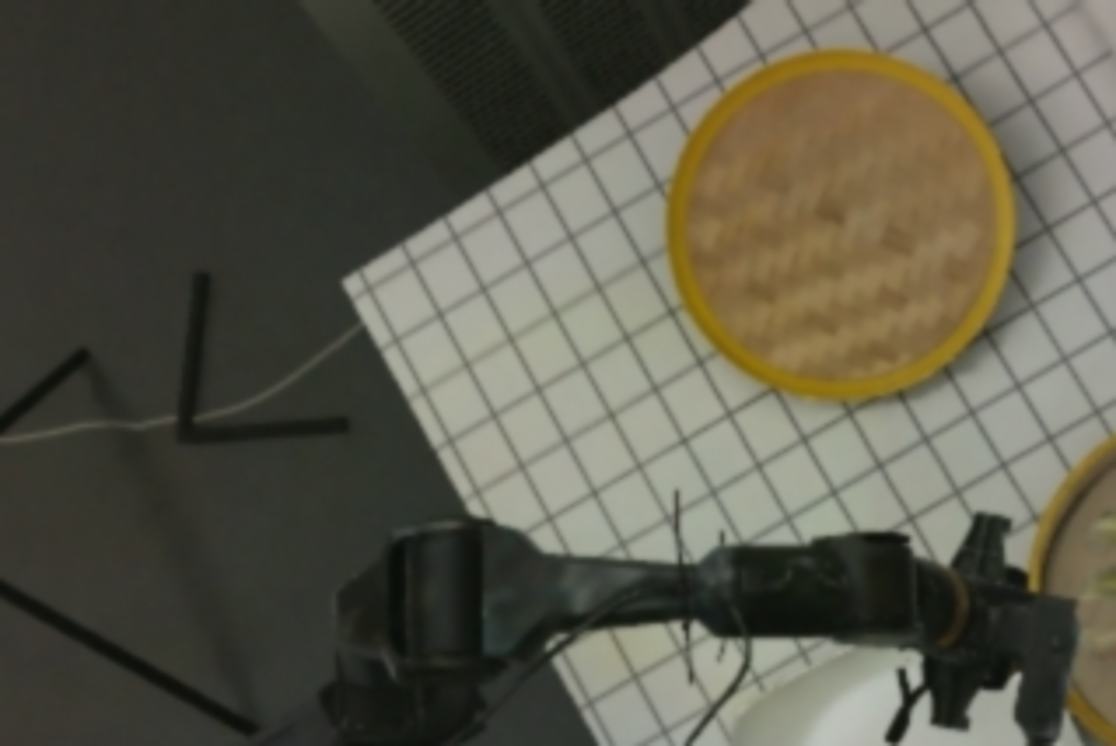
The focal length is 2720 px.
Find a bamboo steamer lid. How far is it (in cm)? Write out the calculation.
Position in the image: (830, 169)
Endpoints: (665, 224), (1014, 224)
Size in pixels = 1014 − 665 = 349 px
True size ≈ 26.1 cm
Depth = focal length × true size / size in pixels = 2720 × 26.1 / 349 = 203.4 cm
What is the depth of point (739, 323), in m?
2.06
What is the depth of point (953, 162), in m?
2.02
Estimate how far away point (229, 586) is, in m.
2.92
